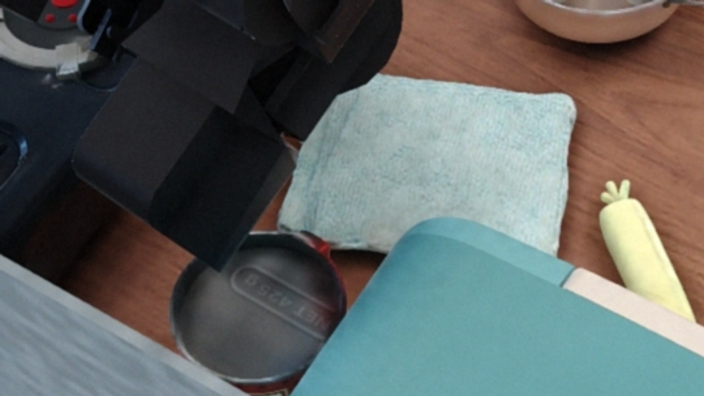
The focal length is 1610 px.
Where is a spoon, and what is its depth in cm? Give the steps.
Pixel: (632, 232)
Edge pixels: (617, 268), (663, 246)
Apparent span = √((663 − 617)² + (268 − 246)²) = 51 px
True span ≈ 2.1 cm
Depth = focal length × true span ÷ apparent span = 1610 × 2.1 ÷ 51 = 66.3 cm
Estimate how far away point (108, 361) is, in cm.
47.3
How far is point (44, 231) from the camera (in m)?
0.68
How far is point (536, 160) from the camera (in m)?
0.71
